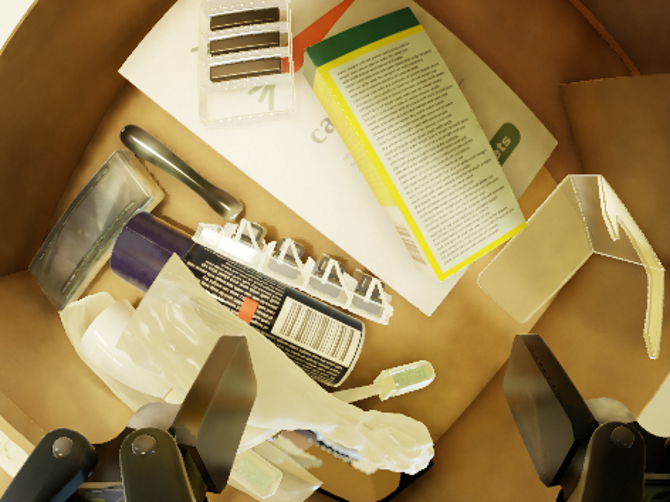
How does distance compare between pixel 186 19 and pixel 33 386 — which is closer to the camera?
pixel 33 386

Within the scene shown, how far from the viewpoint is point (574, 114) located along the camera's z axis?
164mm

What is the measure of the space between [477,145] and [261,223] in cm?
10.8

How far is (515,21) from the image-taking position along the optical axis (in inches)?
6.05

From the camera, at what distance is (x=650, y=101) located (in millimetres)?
101

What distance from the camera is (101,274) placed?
0.177 metres

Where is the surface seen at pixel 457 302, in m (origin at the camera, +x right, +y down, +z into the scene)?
(0.069, 0.029, 0.194)

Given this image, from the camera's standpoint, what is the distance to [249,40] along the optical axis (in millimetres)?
130

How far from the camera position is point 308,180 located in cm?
15.0

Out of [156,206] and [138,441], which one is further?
[156,206]

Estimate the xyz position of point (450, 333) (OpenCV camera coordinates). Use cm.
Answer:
(6.6, 4.8, 19.7)

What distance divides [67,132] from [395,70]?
158 mm

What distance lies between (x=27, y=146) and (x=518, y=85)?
24.9 centimetres

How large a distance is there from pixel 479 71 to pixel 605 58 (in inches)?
3.79

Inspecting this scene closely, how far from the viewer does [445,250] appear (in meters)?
0.131

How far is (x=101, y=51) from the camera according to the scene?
0.125 m
